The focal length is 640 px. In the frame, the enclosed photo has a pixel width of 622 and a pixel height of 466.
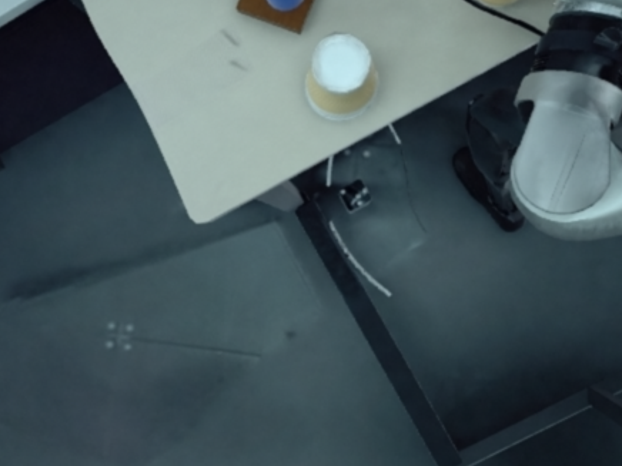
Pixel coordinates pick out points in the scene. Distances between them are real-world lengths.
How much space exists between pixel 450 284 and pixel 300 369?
14.72 inches

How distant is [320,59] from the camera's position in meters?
0.560

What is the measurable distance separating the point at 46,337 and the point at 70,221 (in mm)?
272

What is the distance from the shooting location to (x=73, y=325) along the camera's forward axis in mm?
1443

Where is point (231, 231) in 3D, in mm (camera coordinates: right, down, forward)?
(-178, -3, 1422)

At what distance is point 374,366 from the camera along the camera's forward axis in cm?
140.2

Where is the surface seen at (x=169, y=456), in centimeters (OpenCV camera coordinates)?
(-31.8, 50.0, 142.8)

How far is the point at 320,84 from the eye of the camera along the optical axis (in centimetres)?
55.7

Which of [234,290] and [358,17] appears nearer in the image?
[358,17]

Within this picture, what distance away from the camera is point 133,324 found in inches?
56.47

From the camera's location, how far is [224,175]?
0.644m

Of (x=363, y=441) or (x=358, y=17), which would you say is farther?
(x=363, y=441)

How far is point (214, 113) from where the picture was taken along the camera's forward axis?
64.5 cm

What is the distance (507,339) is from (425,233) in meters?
0.281

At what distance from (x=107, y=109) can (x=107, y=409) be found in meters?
0.688

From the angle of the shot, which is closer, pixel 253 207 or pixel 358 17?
pixel 358 17

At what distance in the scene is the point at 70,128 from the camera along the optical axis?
144.6 centimetres

